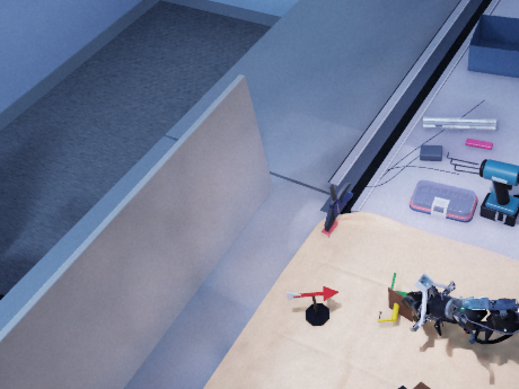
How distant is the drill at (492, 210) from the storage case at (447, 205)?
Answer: 0.13 m
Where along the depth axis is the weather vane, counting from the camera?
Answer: 1.66 m
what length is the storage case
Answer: 0.19 m
